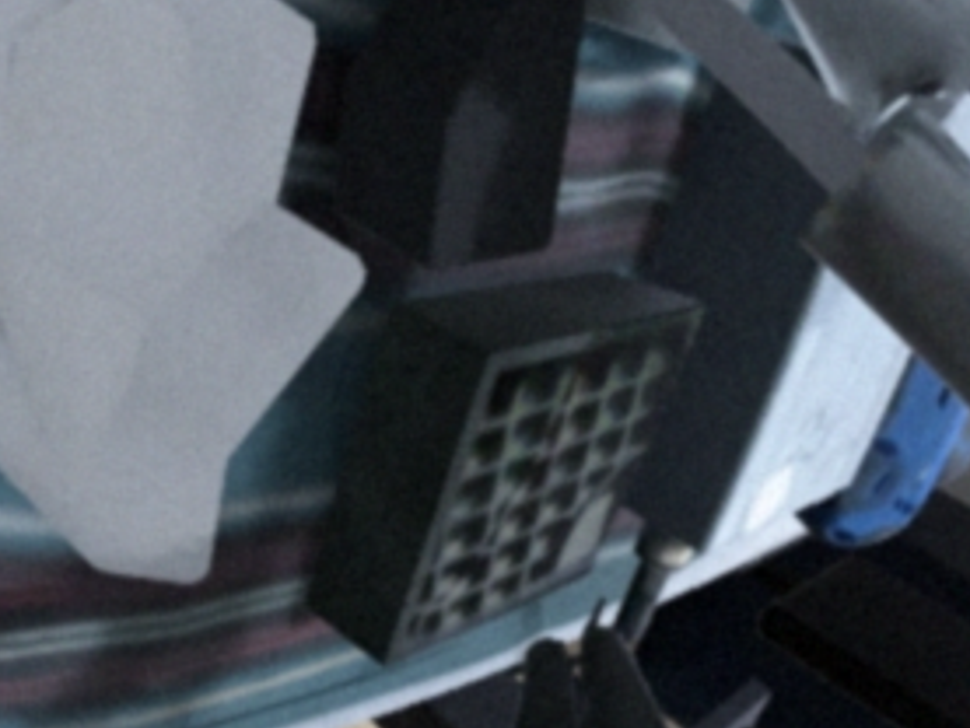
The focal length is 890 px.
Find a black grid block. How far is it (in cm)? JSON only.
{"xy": [481, 523], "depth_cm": 13.6}
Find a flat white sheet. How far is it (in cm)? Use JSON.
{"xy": [127, 316], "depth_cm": 9.4}
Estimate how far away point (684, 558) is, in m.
0.181
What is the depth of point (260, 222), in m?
0.098
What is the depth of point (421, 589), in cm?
13.3
